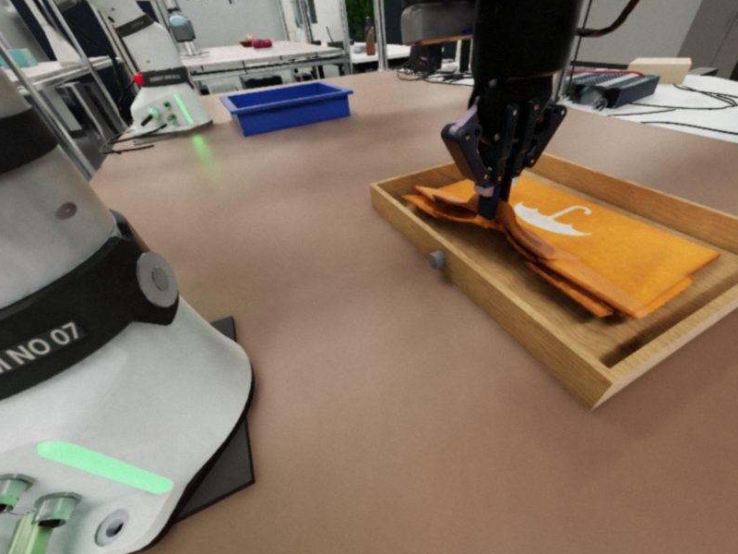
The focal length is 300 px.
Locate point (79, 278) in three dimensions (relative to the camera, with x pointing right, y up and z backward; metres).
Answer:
(-0.123, -0.001, -0.141)

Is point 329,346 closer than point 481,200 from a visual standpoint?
Yes

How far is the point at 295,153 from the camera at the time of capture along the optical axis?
2.423 feet

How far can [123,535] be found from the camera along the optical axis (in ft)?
0.565

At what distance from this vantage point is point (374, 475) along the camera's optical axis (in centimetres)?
19.5

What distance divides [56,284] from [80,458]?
0.083m

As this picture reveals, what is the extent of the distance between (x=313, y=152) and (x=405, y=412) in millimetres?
659

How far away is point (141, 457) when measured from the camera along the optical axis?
0.171 m

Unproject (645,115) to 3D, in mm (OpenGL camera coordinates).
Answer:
(707, 406, -724)

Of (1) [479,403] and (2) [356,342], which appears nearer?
(1) [479,403]

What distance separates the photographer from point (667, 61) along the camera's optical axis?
3.143 feet

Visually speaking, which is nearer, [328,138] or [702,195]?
[702,195]

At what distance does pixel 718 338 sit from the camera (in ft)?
0.768

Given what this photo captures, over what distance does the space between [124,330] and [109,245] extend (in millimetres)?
43

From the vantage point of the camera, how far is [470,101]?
251 millimetres

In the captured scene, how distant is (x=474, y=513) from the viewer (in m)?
0.170

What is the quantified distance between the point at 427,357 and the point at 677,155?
659 millimetres
